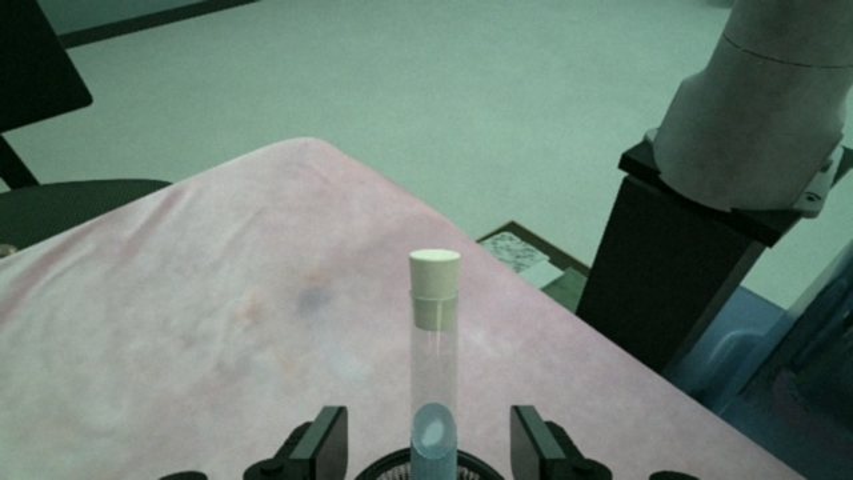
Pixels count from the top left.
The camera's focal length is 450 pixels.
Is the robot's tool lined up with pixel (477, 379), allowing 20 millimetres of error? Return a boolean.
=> False
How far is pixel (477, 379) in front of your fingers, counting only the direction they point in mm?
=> 195
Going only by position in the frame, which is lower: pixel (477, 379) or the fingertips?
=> The fingertips
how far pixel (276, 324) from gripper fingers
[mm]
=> 265
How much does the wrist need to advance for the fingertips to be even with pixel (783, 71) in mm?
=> 228
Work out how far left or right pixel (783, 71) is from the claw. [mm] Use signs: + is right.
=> +286
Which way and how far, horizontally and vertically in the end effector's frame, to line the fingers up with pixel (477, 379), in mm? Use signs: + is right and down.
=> (+35, +42)
